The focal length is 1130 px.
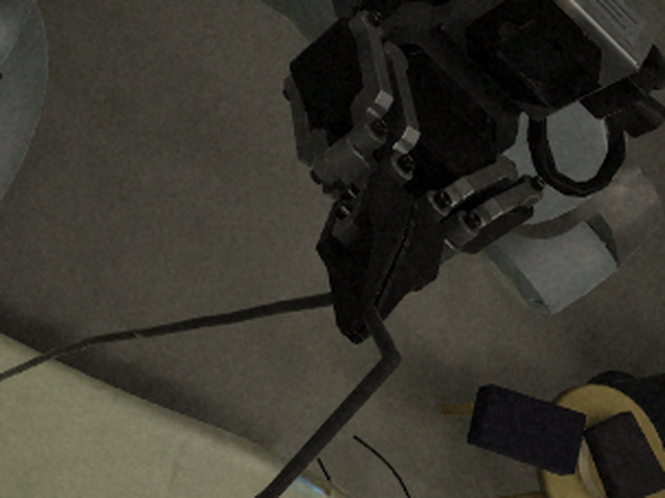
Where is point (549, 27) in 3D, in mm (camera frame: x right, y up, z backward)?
(63, 66, -354)

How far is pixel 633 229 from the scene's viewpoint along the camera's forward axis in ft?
2.666

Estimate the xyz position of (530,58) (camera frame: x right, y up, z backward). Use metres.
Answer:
(0.063, 0.062, -0.383)

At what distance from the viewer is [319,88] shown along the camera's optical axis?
0.368 meters

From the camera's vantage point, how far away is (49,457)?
1.253 meters

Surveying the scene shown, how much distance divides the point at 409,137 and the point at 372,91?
0.060 ft

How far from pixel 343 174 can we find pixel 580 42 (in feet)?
0.262

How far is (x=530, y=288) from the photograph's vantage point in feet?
2.709

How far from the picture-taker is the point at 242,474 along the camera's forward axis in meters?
1.387

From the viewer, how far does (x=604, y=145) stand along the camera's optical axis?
0.661 m

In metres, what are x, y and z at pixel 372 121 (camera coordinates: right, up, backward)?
(0.011, 0.038, -0.342)

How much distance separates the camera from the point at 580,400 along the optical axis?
6.484 feet

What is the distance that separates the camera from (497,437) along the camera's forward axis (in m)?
1.808

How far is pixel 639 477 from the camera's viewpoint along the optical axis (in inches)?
77.22
